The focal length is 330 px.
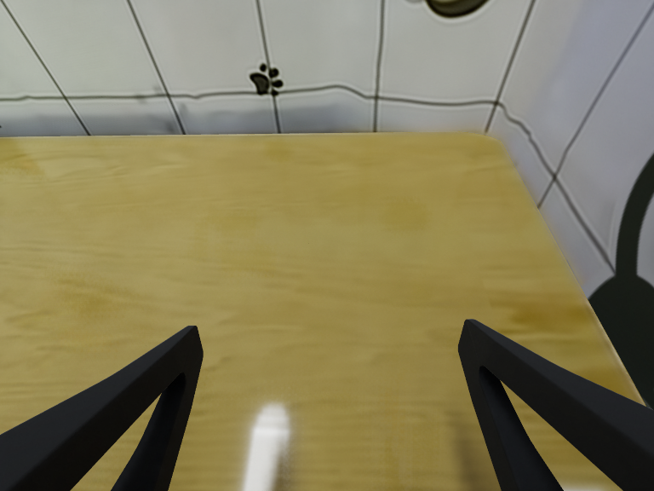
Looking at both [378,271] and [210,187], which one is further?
[210,187]

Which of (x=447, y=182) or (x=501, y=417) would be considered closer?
(x=501, y=417)

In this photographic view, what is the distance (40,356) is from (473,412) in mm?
277

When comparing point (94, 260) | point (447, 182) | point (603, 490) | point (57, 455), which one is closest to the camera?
point (57, 455)

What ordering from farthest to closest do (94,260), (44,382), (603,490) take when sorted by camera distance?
(94,260) → (44,382) → (603,490)

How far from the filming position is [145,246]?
275 millimetres

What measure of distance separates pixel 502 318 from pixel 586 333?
0.053 meters

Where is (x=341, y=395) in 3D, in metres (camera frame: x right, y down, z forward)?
(0.008, 0.091, 0.199)

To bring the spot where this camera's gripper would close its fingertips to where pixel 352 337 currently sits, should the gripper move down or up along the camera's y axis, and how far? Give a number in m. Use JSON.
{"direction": "down", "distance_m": 0.031}

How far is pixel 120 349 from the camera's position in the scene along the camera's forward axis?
8.64 inches

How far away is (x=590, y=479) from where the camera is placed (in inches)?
6.73

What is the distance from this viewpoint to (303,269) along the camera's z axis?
0.257 meters

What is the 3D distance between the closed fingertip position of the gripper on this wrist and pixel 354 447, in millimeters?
107

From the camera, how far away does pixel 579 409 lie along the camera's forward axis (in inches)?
2.46

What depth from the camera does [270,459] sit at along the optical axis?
179 millimetres

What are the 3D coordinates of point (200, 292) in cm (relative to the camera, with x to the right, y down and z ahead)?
(-9.5, 3.5, 24.6)

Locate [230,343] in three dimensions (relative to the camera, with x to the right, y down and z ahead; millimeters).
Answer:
(-65, 65, 221)

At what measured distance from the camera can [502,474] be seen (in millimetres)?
88

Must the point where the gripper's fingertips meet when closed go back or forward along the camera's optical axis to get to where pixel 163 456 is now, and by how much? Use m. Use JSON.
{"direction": "back", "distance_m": 0.024}

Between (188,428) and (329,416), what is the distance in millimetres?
81

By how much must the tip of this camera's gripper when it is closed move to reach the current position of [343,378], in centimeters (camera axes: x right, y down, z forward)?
(0.9, 5.2, 9.3)

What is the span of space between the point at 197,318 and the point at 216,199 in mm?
123

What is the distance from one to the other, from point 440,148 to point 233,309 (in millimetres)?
269

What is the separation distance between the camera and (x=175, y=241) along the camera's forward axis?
0.912 feet

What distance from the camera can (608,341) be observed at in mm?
217

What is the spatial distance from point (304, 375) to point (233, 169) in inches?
8.76
